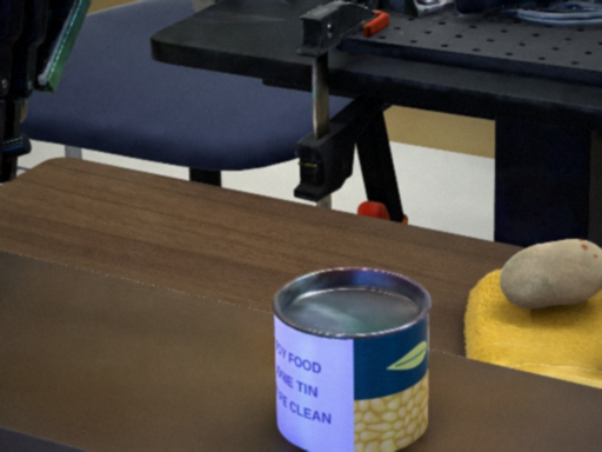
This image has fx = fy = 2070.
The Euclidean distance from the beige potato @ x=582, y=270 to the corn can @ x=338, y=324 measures 0.4 m.
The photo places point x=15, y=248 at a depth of 1.4 m.
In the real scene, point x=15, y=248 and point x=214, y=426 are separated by 0.5 m, point to point.
